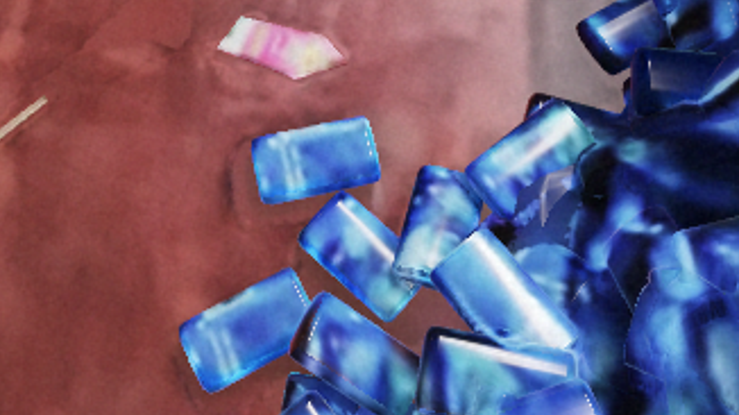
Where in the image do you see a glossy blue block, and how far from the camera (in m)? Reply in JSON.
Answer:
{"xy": [268, 332], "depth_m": 0.385}

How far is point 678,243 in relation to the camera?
0.32m

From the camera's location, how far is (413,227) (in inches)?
15.33

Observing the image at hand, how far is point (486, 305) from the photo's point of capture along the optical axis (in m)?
0.35

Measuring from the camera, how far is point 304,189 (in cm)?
40.1

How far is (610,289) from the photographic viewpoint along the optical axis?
1.186 ft

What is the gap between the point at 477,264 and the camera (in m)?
0.36

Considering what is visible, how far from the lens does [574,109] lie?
0.42 metres

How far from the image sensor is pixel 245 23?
0.43 m
